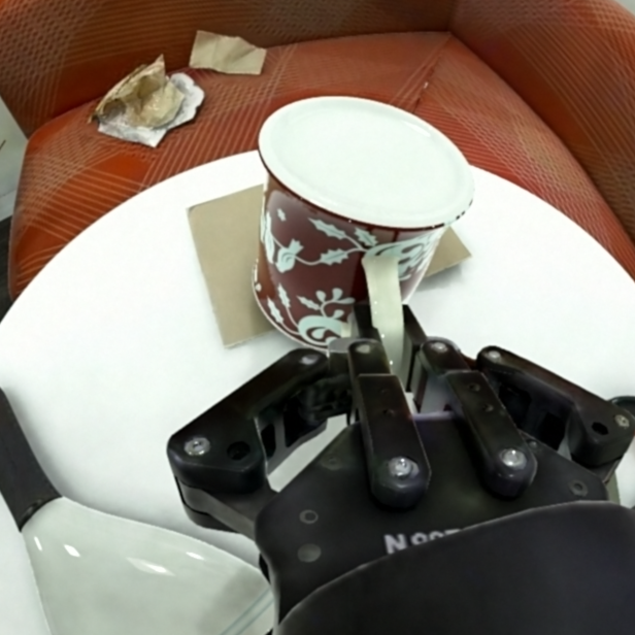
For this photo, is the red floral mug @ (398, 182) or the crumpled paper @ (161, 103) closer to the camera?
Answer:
The red floral mug
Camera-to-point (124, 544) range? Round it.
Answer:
Roughly 6 inches
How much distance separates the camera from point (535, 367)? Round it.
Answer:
Roughly 4 inches
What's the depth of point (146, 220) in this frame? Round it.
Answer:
Roughly 10 inches
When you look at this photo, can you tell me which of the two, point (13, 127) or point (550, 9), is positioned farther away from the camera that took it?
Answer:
Point (13, 127)
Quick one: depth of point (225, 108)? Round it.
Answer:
Roughly 27 inches
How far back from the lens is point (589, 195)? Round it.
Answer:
Roughly 26 inches
